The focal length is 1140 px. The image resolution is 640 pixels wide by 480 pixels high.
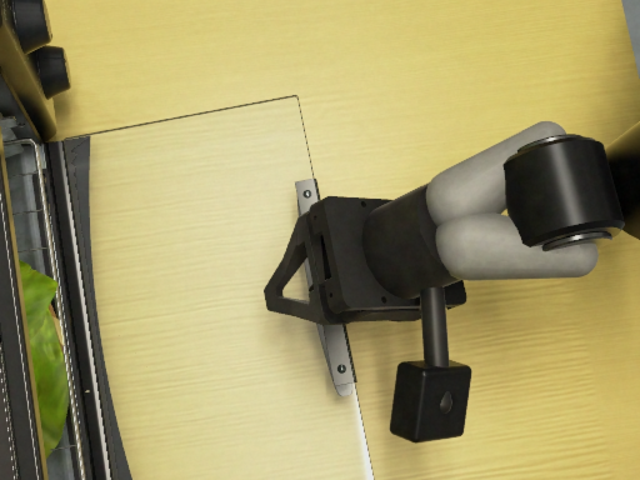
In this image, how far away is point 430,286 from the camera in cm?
63.4

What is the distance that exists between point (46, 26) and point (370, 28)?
26.4 cm

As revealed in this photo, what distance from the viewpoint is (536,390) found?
78.2 centimetres

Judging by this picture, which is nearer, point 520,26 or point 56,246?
point 56,246

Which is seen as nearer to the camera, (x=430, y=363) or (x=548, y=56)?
(x=430, y=363)

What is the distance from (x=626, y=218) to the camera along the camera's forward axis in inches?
23.80

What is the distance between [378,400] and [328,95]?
8.76 inches

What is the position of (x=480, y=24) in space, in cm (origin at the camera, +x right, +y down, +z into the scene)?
(11.9, -16.0, 84.5)

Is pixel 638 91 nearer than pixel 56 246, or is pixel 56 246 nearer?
pixel 56 246

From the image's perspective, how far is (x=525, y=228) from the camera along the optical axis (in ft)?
1.947

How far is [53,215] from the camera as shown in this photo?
75.3cm

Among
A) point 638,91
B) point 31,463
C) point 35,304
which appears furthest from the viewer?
point 638,91

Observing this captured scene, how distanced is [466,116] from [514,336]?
16.3 cm

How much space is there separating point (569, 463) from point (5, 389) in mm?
393

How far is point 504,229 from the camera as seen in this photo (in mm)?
601

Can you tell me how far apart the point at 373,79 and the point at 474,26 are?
0.087 meters

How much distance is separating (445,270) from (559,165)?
0.083m

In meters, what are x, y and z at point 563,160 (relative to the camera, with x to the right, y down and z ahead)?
(0.125, -0.041, 0.586)

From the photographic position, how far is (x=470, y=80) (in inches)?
32.83

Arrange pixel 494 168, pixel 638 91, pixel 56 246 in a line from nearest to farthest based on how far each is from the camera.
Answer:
pixel 494 168 → pixel 56 246 → pixel 638 91

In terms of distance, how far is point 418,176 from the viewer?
81.4 cm

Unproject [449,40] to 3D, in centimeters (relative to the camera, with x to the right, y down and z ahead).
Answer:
(9.6, -14.7, 84.0)

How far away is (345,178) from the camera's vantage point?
811 mm
